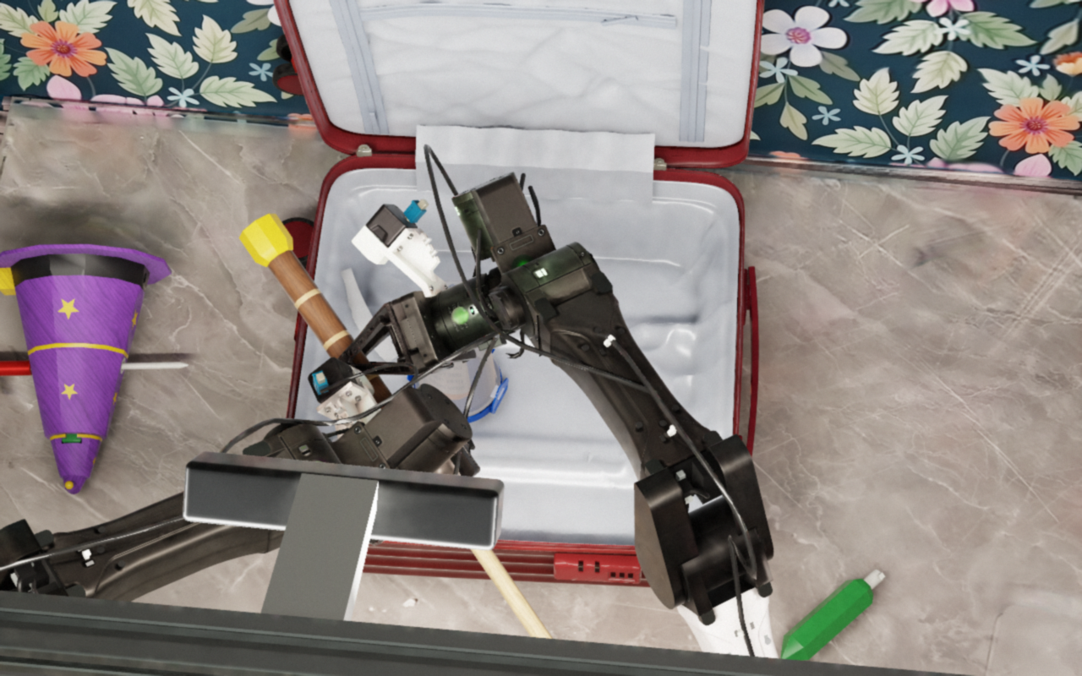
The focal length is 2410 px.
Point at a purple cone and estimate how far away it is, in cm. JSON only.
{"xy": [93, 284], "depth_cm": 226.7}
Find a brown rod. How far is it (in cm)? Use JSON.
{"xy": [312, 308], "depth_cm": 210.1}
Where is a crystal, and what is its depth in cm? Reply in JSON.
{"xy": [801, 635], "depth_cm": 217.3}
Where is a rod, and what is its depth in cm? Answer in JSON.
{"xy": [527, 618], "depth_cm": 206.3}
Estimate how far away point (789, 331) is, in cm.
237.3
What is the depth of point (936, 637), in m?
2.20
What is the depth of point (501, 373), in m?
2.32
